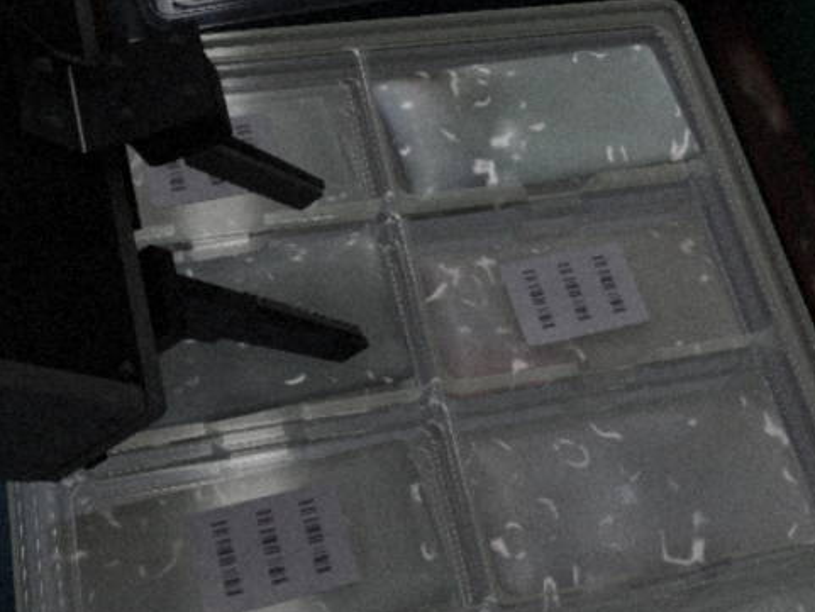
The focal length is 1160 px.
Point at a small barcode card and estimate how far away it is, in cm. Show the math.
Pixel: (571, 297)
Edge pixels: (513, 306), (635, 279)
Apparent span = sqrt((635 - 513)**2 + (306 - 279)**2) = 125 px
True span ~ 5.2 cm
Distance = focal length * true span / apparent span = 1160 * 5.2 / 125 = 48.3 cm
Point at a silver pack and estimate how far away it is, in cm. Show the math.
Pixel: (575, 119)
Edge pixels: (390, 139), (677, 103)
Apparent span = sqrt((677 - 390)**2 + (139 - 103)**2) = 289 px
True span ~ 12.4 cm
Distance = focal length * true span / apparent span = 1160 * 12.4 / 289 = 49.8 cm
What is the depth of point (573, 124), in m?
0.478
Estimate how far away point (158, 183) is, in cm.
44.9
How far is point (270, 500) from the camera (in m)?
0.398
